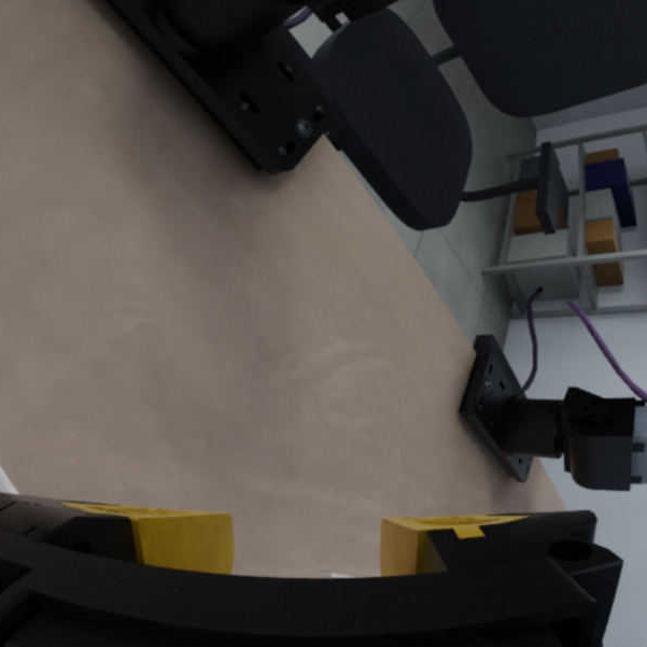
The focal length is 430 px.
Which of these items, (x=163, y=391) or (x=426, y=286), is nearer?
(x=163, y=391)

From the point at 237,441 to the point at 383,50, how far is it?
0.870 metres

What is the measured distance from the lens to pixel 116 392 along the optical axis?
17.8 centimetres

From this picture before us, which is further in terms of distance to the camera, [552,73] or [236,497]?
[552,73]

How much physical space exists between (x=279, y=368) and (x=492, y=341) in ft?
0.856

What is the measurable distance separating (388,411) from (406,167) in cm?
62.8

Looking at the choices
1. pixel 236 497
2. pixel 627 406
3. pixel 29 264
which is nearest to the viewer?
pixel 29 264

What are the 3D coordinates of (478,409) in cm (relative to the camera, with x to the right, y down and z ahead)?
(14.2, 7.9, 37.0)

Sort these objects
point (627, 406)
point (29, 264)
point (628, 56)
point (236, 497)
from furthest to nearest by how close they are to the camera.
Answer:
point (628, 56) > point (627, 406) > point (236, 497) > point (29, 264)

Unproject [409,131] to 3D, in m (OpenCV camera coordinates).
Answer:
(0.177, -0.399, 0.819)

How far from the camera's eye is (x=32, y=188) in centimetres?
15.1

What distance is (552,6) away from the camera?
672mm

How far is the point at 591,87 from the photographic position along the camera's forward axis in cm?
79.4

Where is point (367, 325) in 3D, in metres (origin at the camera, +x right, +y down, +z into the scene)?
(0.031, 0.002, 0.298)

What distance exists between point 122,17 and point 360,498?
0.339 meters

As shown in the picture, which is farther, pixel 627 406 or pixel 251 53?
pixel 627 406

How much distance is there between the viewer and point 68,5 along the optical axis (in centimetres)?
15.1

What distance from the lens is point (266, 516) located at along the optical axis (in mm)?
231

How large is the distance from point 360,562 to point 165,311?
227 mm

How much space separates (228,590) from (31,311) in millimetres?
170

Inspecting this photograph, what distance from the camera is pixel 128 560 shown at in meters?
0.050

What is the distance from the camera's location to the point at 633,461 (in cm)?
29.8

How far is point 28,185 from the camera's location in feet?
0.491
